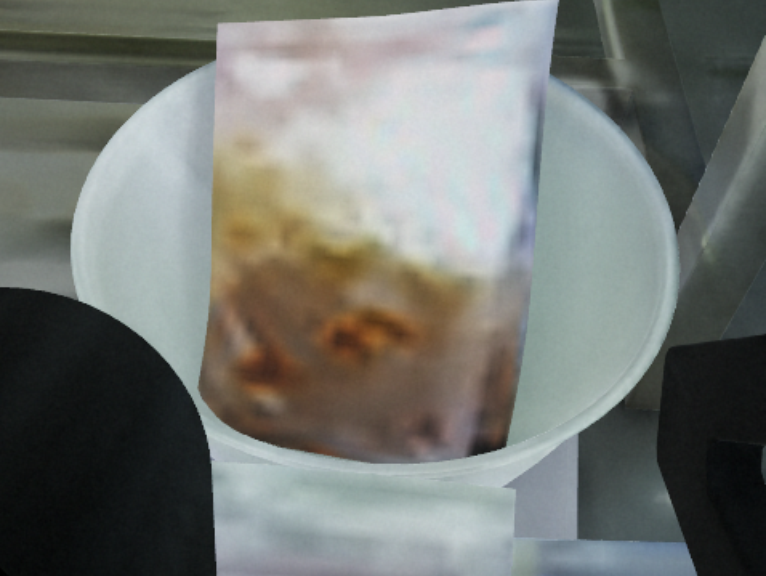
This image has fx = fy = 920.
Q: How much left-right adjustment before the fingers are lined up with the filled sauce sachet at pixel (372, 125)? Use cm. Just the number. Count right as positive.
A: 1.2
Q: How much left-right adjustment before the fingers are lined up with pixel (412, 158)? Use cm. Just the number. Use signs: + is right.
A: 2.0
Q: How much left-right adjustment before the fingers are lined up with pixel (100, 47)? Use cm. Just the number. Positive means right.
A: -6.2
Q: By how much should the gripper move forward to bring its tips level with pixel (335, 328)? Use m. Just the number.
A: 0.079
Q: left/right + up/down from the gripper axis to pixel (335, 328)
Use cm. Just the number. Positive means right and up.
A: [0.4, -1.6]
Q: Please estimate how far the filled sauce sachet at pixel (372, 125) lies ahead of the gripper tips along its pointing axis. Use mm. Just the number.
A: 85
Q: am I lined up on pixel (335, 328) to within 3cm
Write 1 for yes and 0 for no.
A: 1
